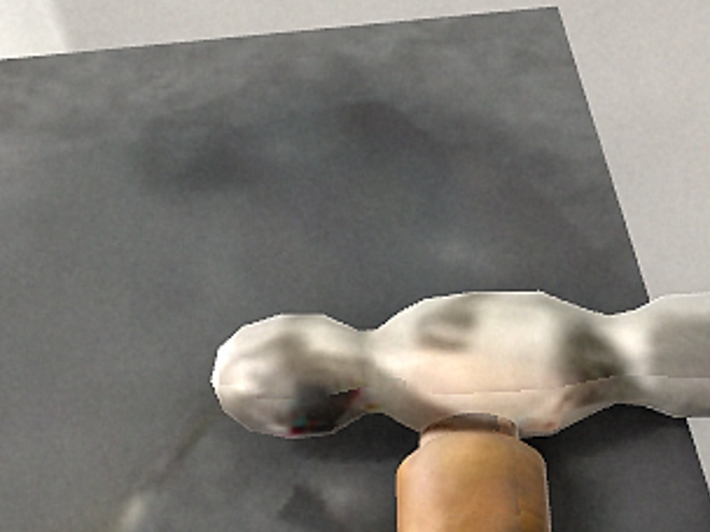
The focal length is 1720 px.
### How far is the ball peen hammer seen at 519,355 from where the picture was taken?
Roughly 31.2 cm.

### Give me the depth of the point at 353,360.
Approximately 31.7 cm.

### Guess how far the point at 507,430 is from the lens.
The depth is 31.2 cm.

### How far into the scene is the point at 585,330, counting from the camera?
It's 31.8 cm away.

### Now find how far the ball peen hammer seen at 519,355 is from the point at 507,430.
approx 1.4 cm

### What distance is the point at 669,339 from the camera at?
It's 31.7 cm away.

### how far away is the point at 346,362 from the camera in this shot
Its depth is about 31.6 cm.

